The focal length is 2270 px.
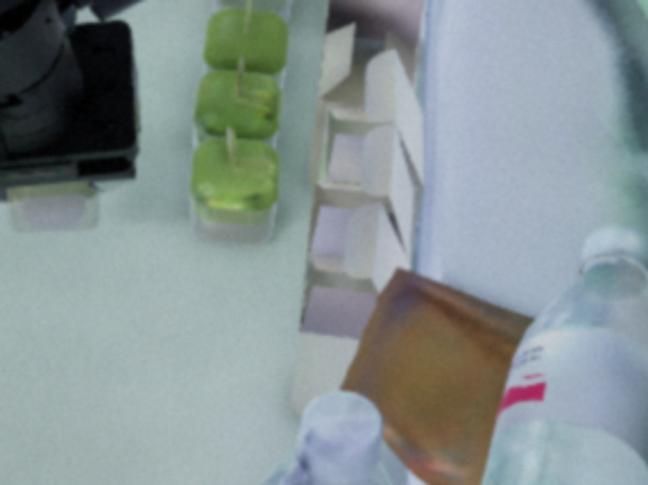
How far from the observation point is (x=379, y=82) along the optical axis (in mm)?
1132

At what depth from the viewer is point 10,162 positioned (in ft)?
3.309

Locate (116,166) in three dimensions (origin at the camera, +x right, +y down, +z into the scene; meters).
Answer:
(-0.094, -0.034, 1.026)

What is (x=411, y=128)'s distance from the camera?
114.4cm

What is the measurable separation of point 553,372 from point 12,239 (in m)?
0.399

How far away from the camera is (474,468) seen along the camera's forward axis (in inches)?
36.41

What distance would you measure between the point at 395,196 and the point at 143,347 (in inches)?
6.18

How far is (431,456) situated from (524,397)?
0.205ft

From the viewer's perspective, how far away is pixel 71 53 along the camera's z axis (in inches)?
38.85

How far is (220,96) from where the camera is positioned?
120.6cm

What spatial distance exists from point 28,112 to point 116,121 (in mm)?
49

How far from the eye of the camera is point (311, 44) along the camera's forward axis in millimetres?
1303

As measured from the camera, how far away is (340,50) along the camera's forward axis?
46.82 inches

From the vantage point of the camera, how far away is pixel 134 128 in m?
1.010

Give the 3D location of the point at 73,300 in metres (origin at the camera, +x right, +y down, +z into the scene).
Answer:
(-0.129, 0.030, 1.163)

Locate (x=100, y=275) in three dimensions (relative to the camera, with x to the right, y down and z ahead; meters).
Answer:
(-0.116, 0.017, 1.175)
